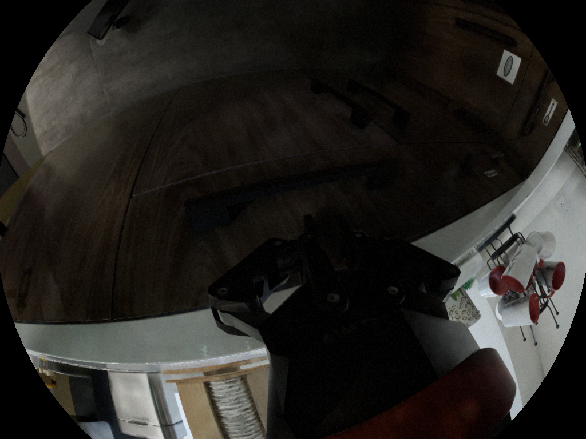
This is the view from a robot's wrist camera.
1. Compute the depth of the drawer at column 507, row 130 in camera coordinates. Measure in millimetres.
315 millimetres, roughly.
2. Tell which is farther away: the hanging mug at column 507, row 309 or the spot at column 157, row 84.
Farther: the spot at column 157, row 84
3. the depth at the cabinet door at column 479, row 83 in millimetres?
Somewhere near 344 millimetres.
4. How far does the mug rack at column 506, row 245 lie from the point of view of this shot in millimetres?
The mug rack at column 506, row 245 sits about 365 millimetres away.
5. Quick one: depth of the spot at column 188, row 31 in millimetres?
Looks like 436 millimetres.
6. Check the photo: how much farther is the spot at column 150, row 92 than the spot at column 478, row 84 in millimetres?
By about 210 millimetres.
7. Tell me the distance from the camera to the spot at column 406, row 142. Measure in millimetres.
I'd estimate 292 millimetres.
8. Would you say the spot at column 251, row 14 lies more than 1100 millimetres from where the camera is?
No.
